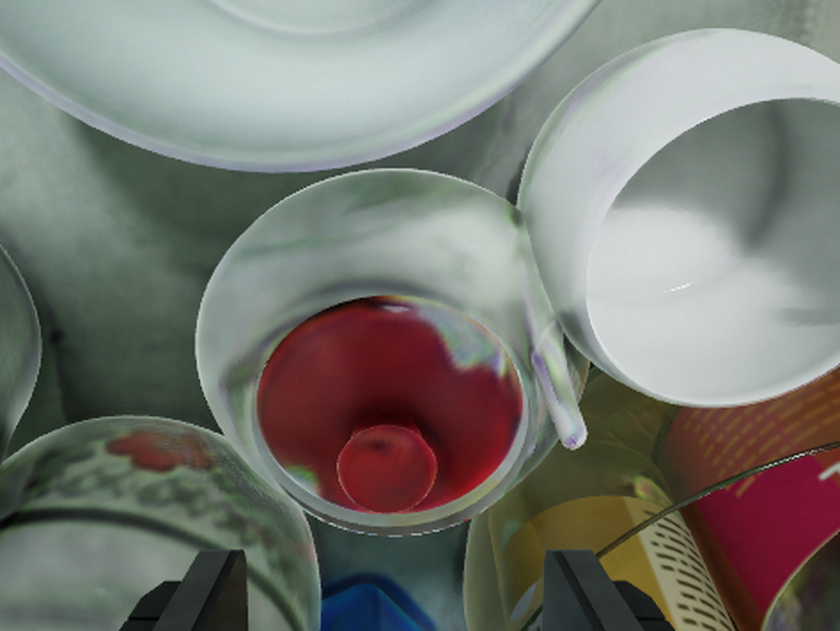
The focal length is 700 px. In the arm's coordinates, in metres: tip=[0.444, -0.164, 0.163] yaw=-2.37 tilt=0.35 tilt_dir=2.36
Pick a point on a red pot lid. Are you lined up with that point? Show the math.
Red pot lid: pixel (447, 394)
Where the gripper would land: (391, 362)
Gap right in the picture ≈ 0.016 m
Gap up in the picture ≈ -0.010 m
Picture right, in the arm's axes = (cos(yaw), sin(yaw)) = (cos(-2.37), sin(-2.37)) = (-0.717, -0.697)
Picture up, in the arm's axes = (-sin(yaw), cos(yaw)) = (0.697, -0.717)
Move = gap right × picture right + gap up × picture up = 0.016 × (-0.717, -0.697) + (-0.010) × (0.697, -0.717) = (-0.018, -0.004) m
Target = tip + move = (0.444, -0.164) + (-0.018, -0.004) = (0.426, -0.168) m
Length of the move = √((-0.018)² + (-0.004)²) = 0.018 m
Lined up (within 0.02 m)? 0.018 < 0.02, so yes
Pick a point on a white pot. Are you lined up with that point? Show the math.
White pot: pixel (311, 259)
Where the gripper would land: (391, 362)
Gap right in the picture ≈ -0.023 m
Gap up in the picture ≈ 0.018 m
Picture right, in the arm's axes = (cos(yaw), sin(yaw)) = (cos(-2.37), sin(-2.37)) = (-0.717, -0.697)
Picture up, in the arm's axes = (-sin(yaw), cos(yaw)) = (0.697, -0.717)
Move = gap right × picture right + gap up × picture up = -0.023 × (-0.717, -0.697) + 0.018 × (0.697, -0.717) = (0.029, 0.003) m
Target = tip + move = (0.444, -0.164) + (0.029, 0.003) = (0.473, -0.161) m
Length of the move = √(0.029² + 0.003²) = 0.029 m
Lined up (within 0.02 m)? 0.029 ≥ 0.02, so no
